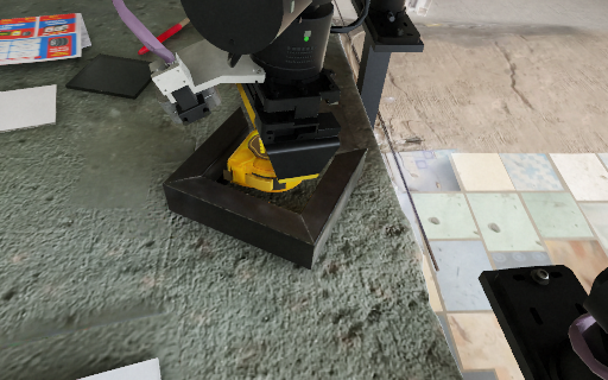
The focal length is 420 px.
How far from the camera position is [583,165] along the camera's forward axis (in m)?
1.683

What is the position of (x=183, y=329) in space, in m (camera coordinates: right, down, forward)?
(-0.092, 0.107, 0.318)

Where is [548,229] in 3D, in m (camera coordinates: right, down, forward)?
(0.858, 0.140, 1.462)

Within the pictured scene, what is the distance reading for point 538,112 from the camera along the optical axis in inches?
74.60

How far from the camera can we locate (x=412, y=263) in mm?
374

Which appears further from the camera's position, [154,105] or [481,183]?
[481,183]

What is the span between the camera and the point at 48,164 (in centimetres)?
43.0

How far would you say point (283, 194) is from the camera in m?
0.421

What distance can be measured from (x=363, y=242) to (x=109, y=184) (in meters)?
0.257

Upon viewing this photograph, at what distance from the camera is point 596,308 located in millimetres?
229

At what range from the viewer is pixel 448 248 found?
1384 mm

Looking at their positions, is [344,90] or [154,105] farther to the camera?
[344,90]

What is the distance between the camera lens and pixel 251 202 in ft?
1.183

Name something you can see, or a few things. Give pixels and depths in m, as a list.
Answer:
- printed paper flyer (46, 35): 0.603 m
- dark square panel (101, 73): 0.542 m
- red writing implement (166, 35): 0.617 m

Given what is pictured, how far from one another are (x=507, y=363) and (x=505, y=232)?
474 millimetres

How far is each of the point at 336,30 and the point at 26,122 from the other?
0.374 metres

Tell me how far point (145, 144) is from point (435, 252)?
1.125 meters

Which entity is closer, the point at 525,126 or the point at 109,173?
the point at 109,173
